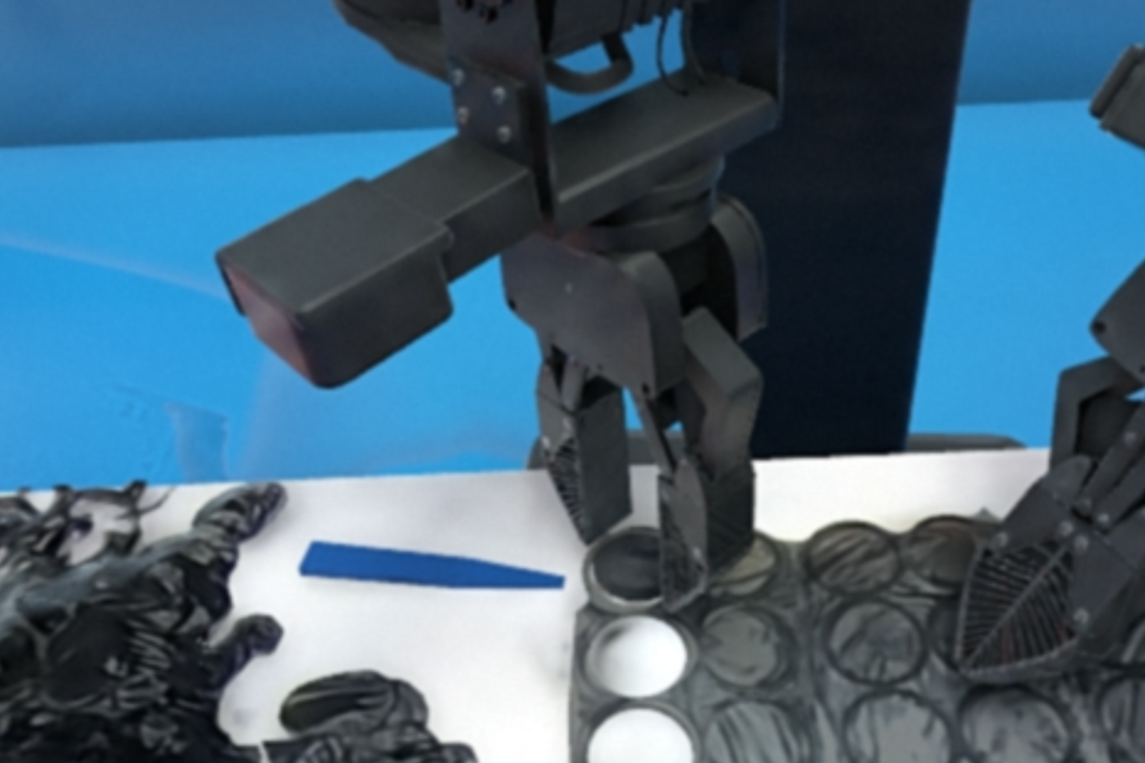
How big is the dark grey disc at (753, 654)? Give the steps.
Actual size ≈ 3.7 cm
Opposite edges: (716, 617), (782, 683)
Apparent size = sqrt((782 - 716)^2 + (683 - 617)^2) = 93 px
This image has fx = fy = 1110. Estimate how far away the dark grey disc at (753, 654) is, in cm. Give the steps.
Distance from the camera = focal length * actual size / apparent size = 1110 * 3.7 / 93 = 44.2 cm
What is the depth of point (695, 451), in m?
0.372
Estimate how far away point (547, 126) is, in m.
0.285
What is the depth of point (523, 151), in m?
0.291
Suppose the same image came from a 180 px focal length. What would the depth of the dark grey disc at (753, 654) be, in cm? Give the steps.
Distance from the camera = focal length * actual size / apparent size = 180 * 3.7 / 93 = 7.2 cm
